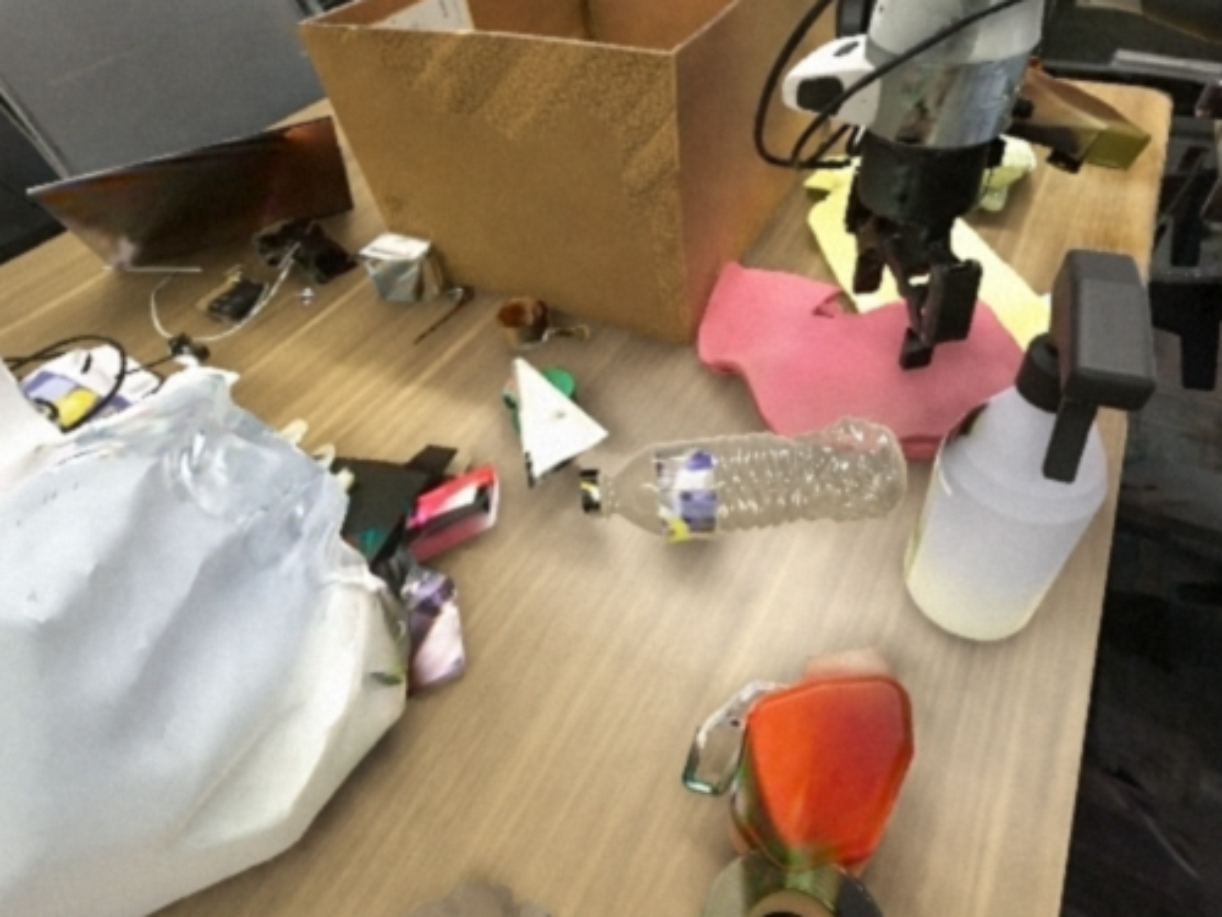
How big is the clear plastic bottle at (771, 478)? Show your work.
Physical size ≈ 20.0 cm
Edge pixels: (601, 500), (903, 462)
Size in the image = √((903 − 601)² + (500 − 462)²) = 304 px
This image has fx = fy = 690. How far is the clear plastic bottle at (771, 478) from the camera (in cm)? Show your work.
Depth = focal length × physical size / size in the image = 690 × 20.0 / 304 = 45.4 cm
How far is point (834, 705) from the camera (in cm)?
34.4
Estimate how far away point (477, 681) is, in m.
0.428
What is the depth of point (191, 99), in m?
1.058
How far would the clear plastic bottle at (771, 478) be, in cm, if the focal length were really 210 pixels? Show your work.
Depth = focal length × physical size / size in the image = 210 × 20.0 / 304 = 13.8 cm
